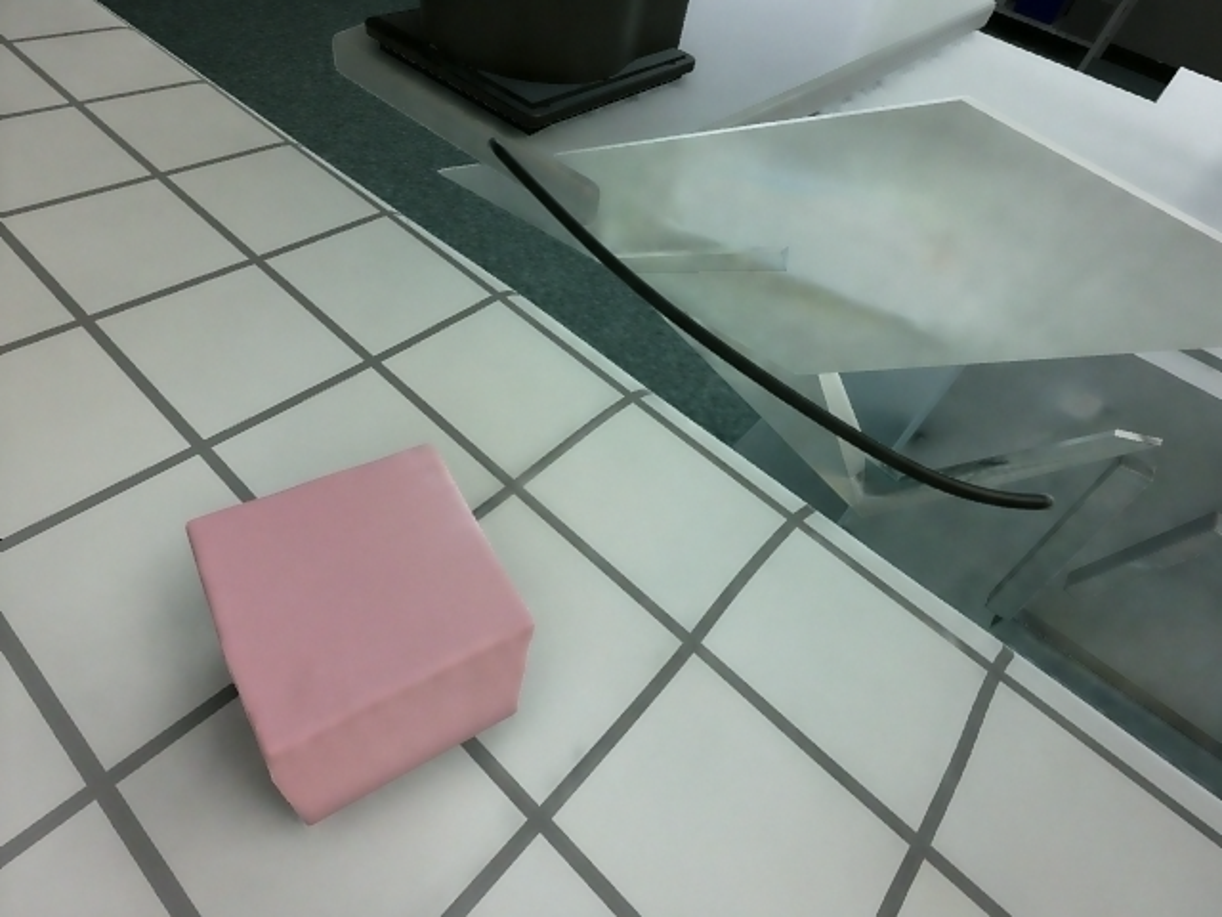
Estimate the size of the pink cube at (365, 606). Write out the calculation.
Physical size ≈ 4.5 cm
Edges: (315, 479), (428, 762)
Size in pixels = sqrt((428 - 315)^2 + (762 - 479)^2) = 305 px
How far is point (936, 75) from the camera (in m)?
0.379
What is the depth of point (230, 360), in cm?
14.8
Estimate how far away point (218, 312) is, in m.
0.157
